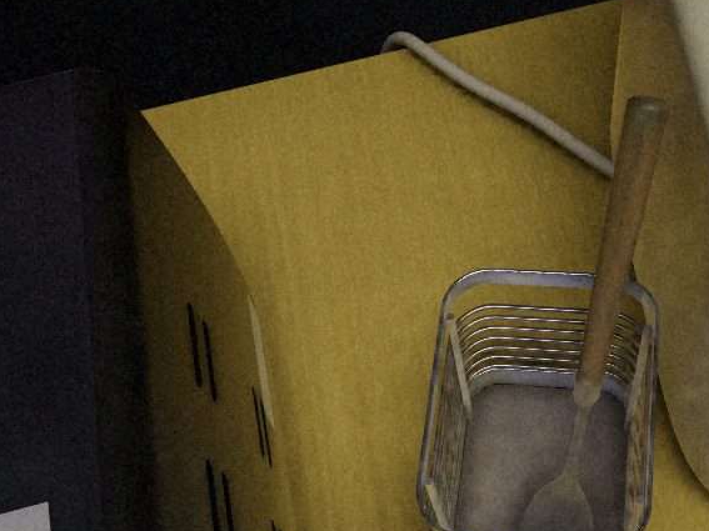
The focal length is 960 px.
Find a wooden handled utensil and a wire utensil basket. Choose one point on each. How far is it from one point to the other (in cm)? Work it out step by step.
Wooden handled utensil: at (542, 520), depth ≈ 37.9 cm
Wire utensil basket: at (519, 456), depth ≈ 41.1 cm
Difference across the image ≈ 2.4 cm
Depth difference = 41.1 − 37.9 = 3.2 cm
Total distance = √(difference across the image² + depth difference²) = √(2.4² + 3.2²) = 4.0 cm
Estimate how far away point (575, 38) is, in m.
0.51
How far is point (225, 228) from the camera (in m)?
0.49
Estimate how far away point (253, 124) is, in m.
0.51
